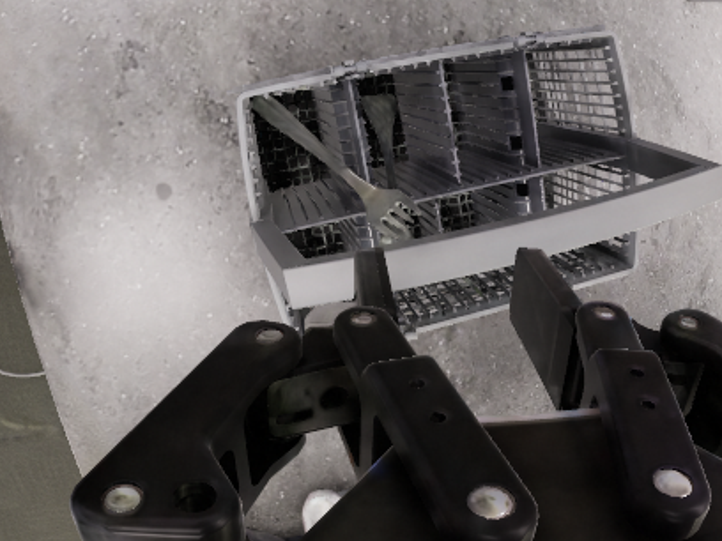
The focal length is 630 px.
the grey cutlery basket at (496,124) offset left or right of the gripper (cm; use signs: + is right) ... 7.1
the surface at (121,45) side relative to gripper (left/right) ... left
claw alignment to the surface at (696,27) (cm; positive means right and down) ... 27.9, -7.4
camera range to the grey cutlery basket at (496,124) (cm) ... 37.1
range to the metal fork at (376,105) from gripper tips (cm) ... 25.2
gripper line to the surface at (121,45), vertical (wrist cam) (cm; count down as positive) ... -4.9
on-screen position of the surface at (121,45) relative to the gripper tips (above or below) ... above
